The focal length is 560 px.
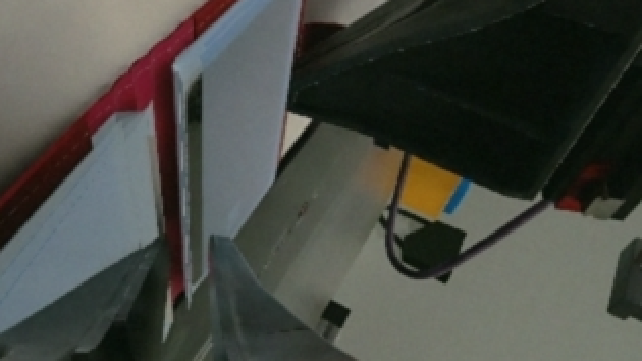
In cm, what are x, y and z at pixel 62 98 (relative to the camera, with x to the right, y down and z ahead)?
(-4.5, -1.4, 9.0)

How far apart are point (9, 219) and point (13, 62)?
0.03m

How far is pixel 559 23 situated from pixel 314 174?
165 mm

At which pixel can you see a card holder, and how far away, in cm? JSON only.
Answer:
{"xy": [251, 23], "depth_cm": 13.3}

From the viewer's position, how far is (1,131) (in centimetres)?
7.9

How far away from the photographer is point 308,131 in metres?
0.26

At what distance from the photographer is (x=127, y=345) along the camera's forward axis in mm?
90

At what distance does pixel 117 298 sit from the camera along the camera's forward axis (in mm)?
95

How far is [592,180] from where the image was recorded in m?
0.17

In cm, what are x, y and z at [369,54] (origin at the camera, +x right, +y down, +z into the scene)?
(1.2, -3.7, 16.9)

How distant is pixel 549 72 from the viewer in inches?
6.73

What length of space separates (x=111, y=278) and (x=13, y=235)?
23mm

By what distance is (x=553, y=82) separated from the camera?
0.569ft

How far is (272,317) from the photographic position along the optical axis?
9.2cm

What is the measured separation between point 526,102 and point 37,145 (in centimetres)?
13.5
